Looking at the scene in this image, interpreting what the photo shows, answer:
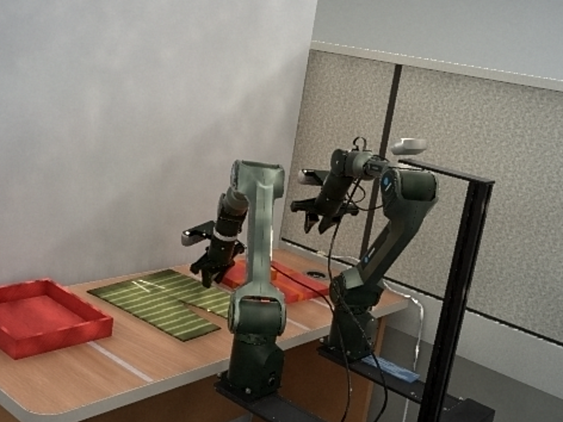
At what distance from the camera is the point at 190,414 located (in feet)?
6.495

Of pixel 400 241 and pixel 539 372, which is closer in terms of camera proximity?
pixel 400 241

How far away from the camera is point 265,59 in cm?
192.8

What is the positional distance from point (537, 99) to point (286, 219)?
814mm

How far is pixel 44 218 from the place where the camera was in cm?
155.0

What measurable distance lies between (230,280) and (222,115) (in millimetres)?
426

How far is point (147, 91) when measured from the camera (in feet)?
5.451

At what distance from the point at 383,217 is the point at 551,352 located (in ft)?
1.774

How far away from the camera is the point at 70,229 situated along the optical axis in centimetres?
160.8

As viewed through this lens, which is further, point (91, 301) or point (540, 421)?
point (540, 421)

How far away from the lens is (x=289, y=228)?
7.151 feet

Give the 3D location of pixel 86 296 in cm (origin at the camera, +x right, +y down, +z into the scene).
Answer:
(-43.1, 18.8, 160.4)

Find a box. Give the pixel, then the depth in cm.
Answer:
(18, 308), 147.8 cm

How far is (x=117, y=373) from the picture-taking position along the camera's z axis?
1.289 meters

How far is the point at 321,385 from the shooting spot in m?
2.097

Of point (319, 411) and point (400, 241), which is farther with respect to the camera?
point (319, 411)

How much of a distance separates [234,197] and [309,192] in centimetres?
59.4

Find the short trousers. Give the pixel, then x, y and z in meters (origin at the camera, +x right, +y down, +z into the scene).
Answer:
[167,309], at (-0.249, 0.215, 1.592)

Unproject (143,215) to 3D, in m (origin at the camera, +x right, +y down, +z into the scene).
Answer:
(-0.334, 0.010, 1.756)
